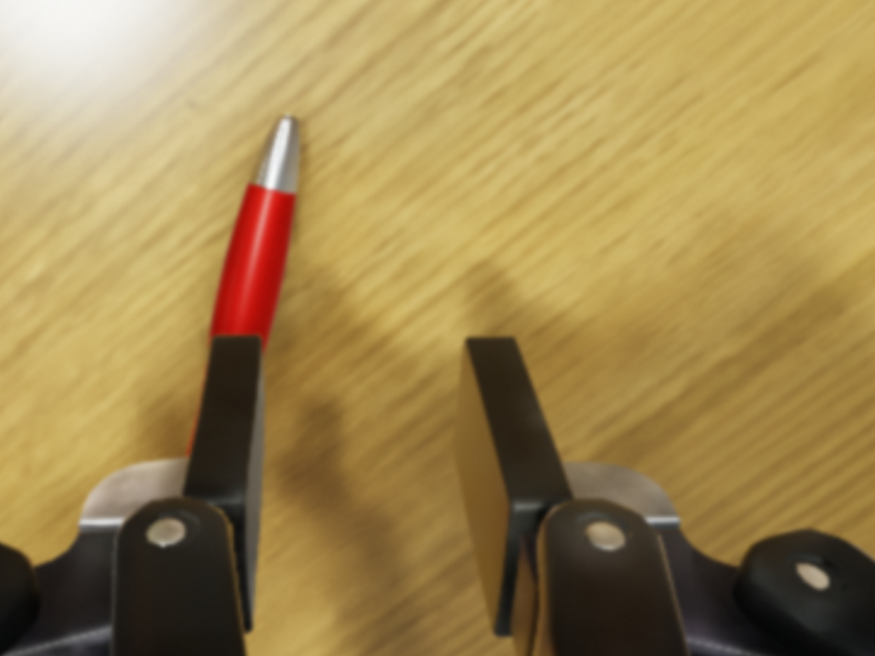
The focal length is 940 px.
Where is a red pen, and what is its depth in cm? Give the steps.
Pixel: (258, 227)
Edge pixels: (230, 233), (289, 246)
Apparent size = √((289 − 230)² + (246 − 233)²) = 60 px
Actual size ≈ 1.2 cm
Distance from the camera = focal length × actual size ÷ apparent size = 940 × 1.2 ÷ 60 = 18.8 cm
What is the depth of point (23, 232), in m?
0.201
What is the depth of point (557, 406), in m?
0.219
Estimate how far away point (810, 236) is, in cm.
21.0
